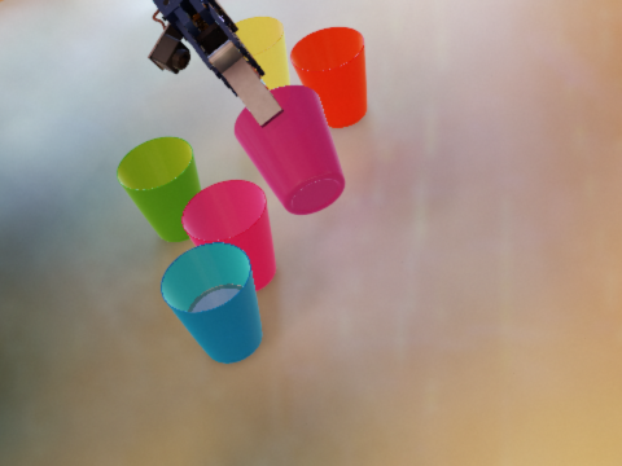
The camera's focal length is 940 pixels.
The overall length of the blue plastic cup at pixel column 226, row 328 works out to 10.2 cm.
For the blue plastic cup at pixel column 226, row 328, the width is 7.0 cm.
